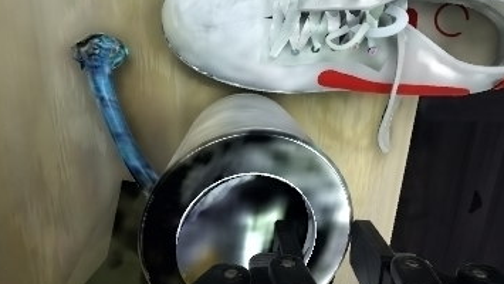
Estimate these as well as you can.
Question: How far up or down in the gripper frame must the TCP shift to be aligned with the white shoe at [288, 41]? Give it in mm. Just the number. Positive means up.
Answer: 83

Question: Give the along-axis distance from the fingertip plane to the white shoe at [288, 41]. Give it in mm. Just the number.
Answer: 111

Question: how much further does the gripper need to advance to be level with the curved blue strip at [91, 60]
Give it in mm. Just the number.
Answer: 133

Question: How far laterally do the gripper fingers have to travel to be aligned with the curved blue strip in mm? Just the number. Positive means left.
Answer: 135

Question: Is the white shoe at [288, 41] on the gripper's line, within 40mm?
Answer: No

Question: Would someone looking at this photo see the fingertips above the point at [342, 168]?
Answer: No

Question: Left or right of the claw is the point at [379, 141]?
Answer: right

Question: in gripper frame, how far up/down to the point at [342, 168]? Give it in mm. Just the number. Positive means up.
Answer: -13

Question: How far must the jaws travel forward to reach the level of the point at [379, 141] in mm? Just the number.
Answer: 121

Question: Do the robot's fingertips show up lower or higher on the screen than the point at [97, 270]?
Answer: Higher

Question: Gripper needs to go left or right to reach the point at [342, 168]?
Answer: right

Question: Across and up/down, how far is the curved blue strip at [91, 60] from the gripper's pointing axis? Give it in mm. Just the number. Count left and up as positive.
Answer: [135, 71]

